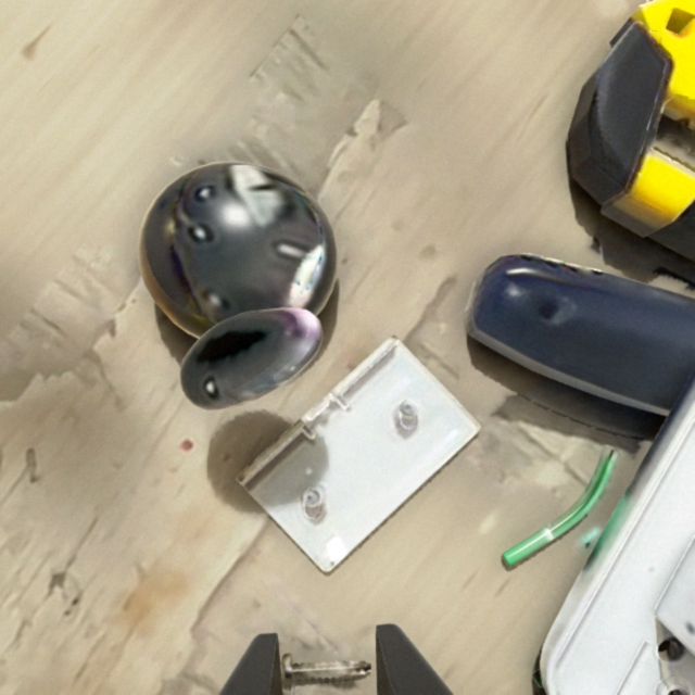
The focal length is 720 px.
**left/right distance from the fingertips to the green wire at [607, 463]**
Right 6 centimetres

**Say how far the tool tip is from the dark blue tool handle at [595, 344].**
Around 7 centimetres

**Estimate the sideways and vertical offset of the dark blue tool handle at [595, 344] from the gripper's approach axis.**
Right 5 centimetres and up 3 centimetres

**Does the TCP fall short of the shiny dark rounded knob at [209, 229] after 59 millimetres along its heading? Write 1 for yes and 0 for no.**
0

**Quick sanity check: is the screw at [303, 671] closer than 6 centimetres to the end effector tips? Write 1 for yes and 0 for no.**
1

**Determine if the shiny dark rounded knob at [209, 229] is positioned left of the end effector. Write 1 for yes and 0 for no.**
1

